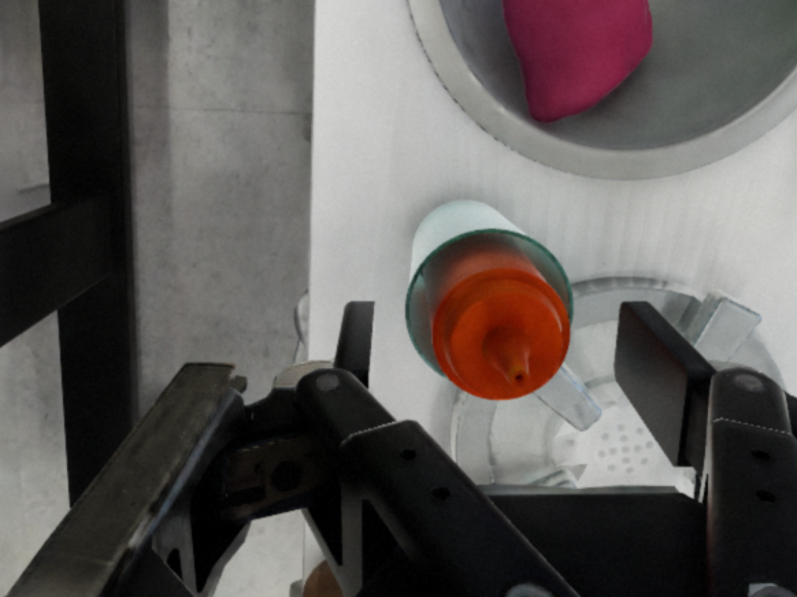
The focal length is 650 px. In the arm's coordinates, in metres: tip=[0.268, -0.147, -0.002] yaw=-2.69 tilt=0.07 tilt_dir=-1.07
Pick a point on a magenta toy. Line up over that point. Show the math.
Magenta toy: pixel (566, 22)
Going straight down, the gripper lands at: (461, 252)
Gap right in the picture: about 0.037 m
Gap up in the picture: about 0.084 m
Picture right, in the arm's axes = (cos(yaw), sin(yaw)) = (cos(-2.69), sin(-2.69)) = (-0.900, -0.436)
Picture up, in the arm's axes = (-sin(yaw), cos(yaw)) = (0.436, -0.900)
Move = gap right * picture right + gap up * picture up = 0.037 * (-0.900, -0.436) + 0.084 * (0.436, -0.900) = (0.003, -0.092) m
Goal = tip + move = (0.268, -0.147) + (0.003, -0.092) = (0.271, -0.239) m
Distance to move = sqrt(0.003^2 + (-0.092)^2) = 0.092 m
Already lined up (within 0.02 m)? 0.092 >= 0.02, so no
